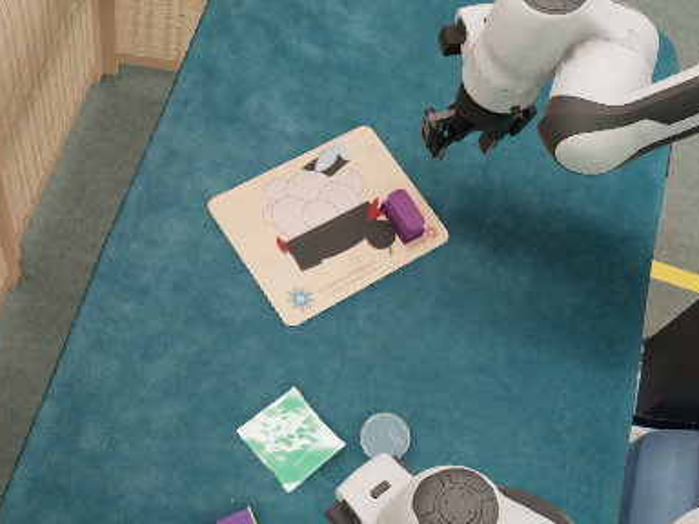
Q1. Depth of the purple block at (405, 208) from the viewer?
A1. 138 centimeters.

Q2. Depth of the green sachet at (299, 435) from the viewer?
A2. 127 centimeters.

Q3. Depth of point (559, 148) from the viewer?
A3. 104 centimeters.

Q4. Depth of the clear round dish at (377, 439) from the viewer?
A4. 129 centimeters.

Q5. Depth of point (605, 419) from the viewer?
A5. 135 centimeters.

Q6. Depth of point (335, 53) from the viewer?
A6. 151 centimeters.

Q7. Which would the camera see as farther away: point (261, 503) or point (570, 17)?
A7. Point (261, 503).

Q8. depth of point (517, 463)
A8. 131 centimeters.

